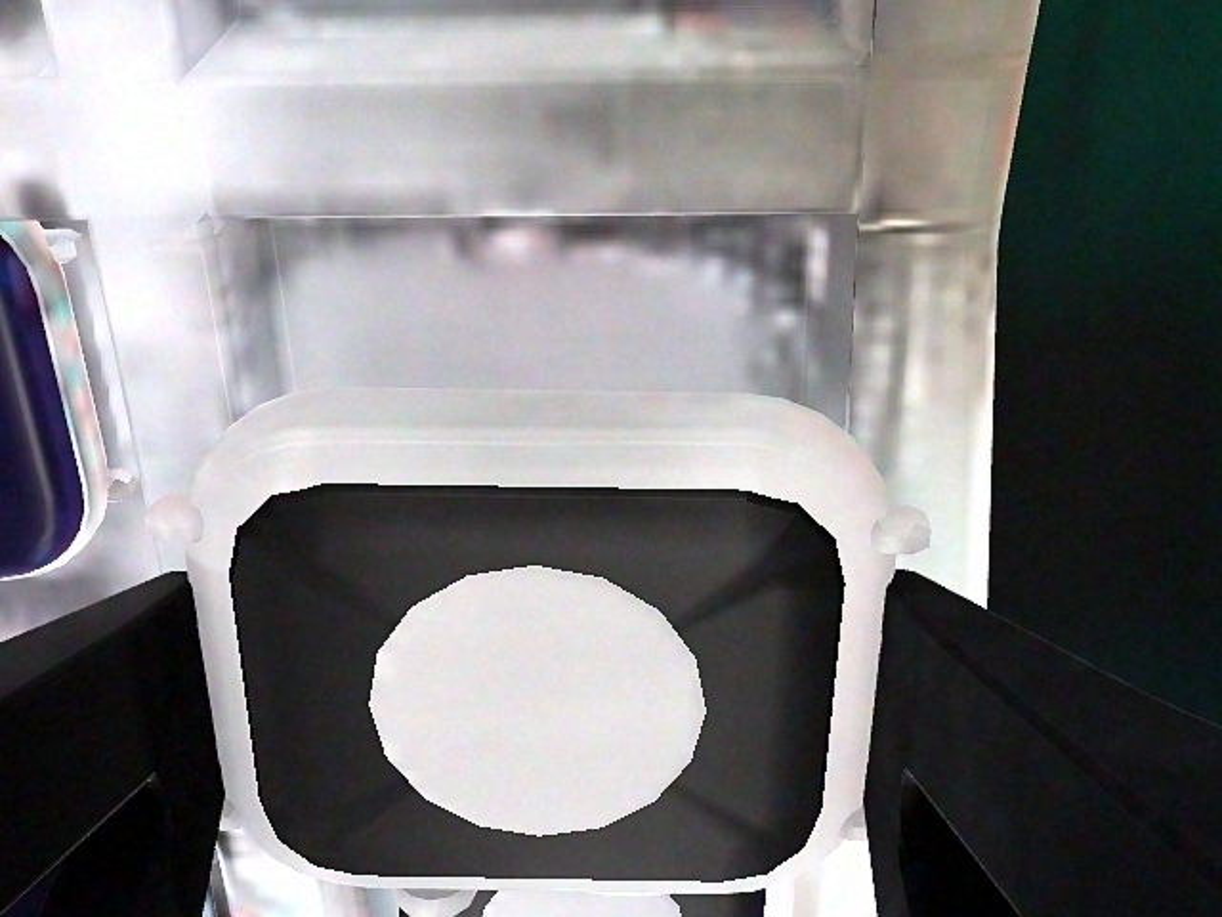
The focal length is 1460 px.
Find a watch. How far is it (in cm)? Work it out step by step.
Position in the image: (499, 640)
Edge pixels: (202, 648), (878, 659)
Size in pixels = √((878 − 202)² + (659 − 648)²) = 676 px
Actual size ≈ 4.3 cm
Distance = focal length × actual size / size in pixels = 1460 × 4.3 / 676 = 9.3 cm
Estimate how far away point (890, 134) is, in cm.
10.7
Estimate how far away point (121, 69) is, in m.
0.108
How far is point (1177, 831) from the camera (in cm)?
5.0
